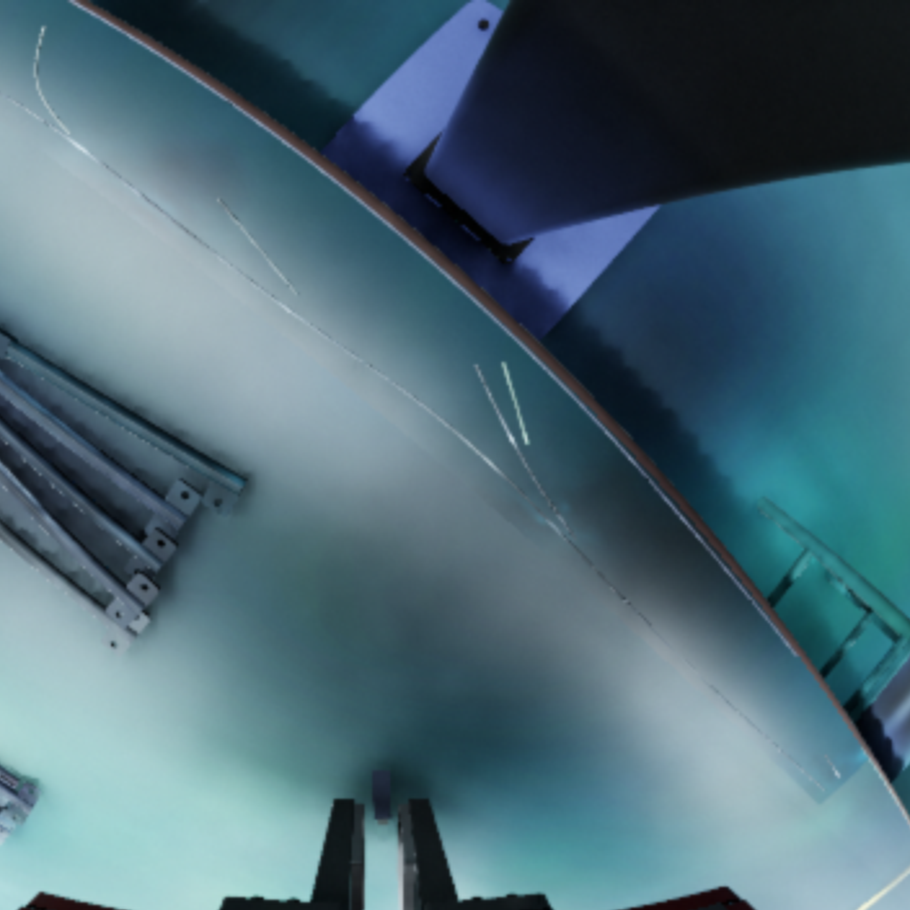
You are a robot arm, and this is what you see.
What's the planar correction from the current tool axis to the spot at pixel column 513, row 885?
5.3 centimetres to the right; 4.6 centimetres down.
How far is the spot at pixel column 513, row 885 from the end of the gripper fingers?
About 7.7 centimetres.
